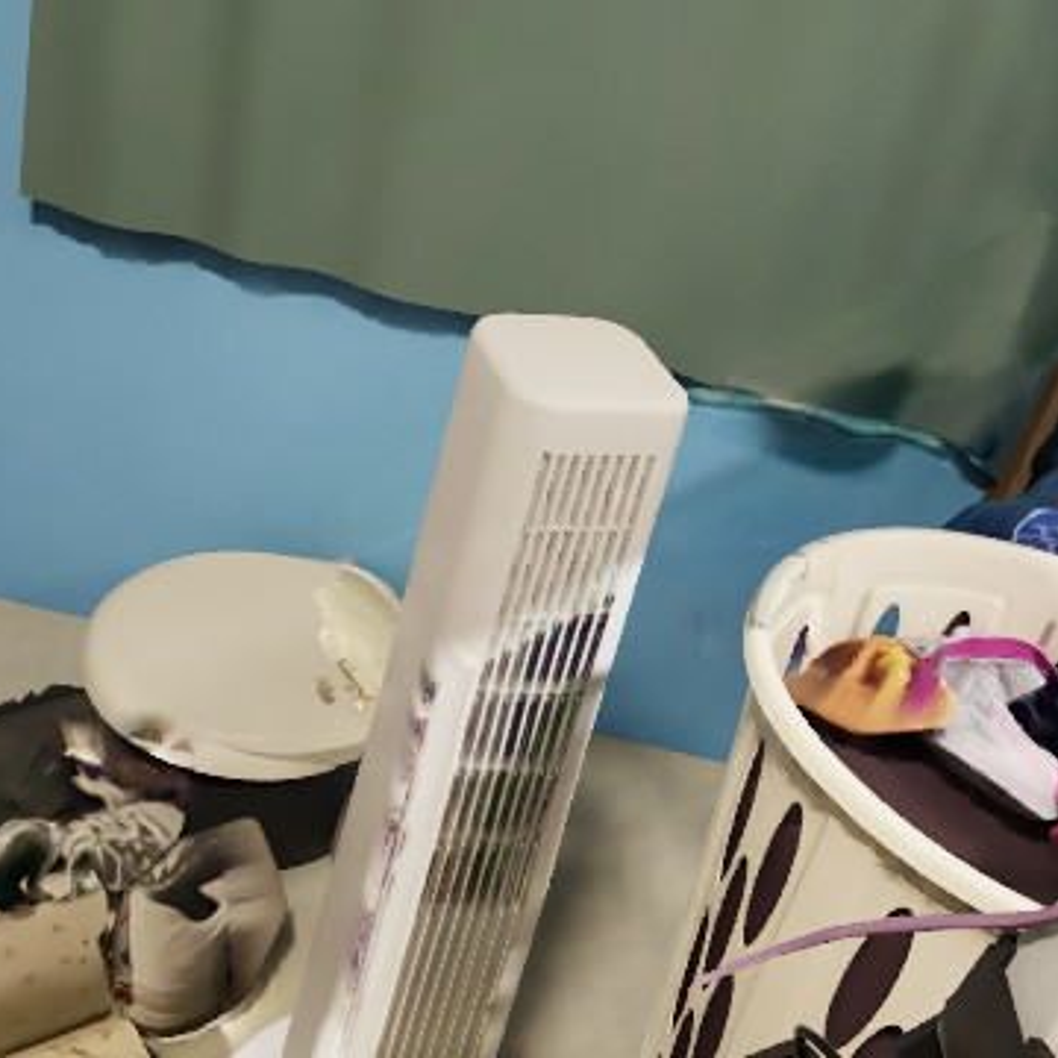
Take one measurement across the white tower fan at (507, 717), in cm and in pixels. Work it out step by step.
True size ≈ 15.5 cm
Opposite edges: (382, 676), (587, 744)
Apparent size = sqrt((587 - 382)^2 + (744 - 676)^2) = 216 px
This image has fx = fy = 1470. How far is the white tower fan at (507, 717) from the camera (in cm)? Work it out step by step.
Depth = focal length * true size / apparent size = 1470 * 15.5 / 216 = 105.5 cm
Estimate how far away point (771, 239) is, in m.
1.426
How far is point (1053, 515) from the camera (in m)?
1.191
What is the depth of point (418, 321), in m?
1.536
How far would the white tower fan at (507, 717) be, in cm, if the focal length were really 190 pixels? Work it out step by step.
Depth = focal length * true size / apparent size = 190 * 15.5 / 216 = 13.6 cm
